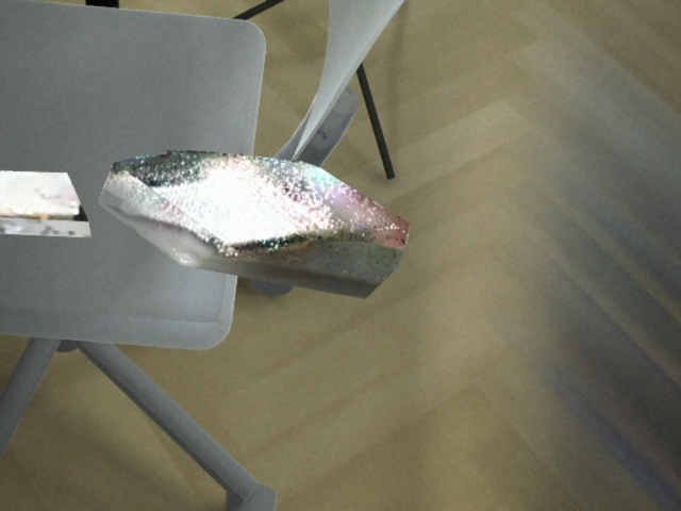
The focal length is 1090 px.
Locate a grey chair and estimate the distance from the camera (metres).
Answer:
[369,16], 0.848 metres

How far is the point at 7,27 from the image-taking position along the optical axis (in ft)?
3.744

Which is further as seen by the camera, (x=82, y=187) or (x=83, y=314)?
(x=82, y=187)

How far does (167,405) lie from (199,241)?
57.1 centimetres

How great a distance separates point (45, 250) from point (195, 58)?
0.939 feet

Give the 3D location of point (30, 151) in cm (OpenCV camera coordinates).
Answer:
(-29.6, -9.9, 103.7)

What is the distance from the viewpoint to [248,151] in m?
1.081

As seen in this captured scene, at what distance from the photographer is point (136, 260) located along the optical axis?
96.9 cm

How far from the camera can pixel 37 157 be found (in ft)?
3.392

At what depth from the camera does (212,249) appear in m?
0.717

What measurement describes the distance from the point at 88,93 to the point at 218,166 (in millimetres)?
429

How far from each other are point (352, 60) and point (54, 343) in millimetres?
607

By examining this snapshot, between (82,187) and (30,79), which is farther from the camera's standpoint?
(30,79)

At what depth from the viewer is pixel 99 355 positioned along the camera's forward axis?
1.255m

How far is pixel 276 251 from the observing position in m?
0.715

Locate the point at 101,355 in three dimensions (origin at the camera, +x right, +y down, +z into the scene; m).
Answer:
(-0.276, 0.115, 1.254)

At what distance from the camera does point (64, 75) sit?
3.623 feet

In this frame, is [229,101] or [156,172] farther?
[229,101]
